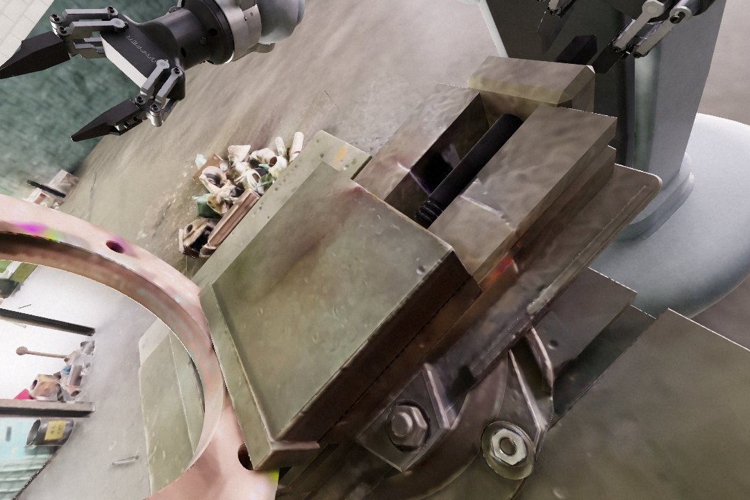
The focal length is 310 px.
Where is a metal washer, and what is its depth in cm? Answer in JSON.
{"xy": [490, 461], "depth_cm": 22.6}
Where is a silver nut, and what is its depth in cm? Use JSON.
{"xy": [505, 432], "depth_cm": 21.8}
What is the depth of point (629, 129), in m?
0.46
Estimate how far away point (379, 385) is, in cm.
20.6
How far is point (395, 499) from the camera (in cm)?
24.4
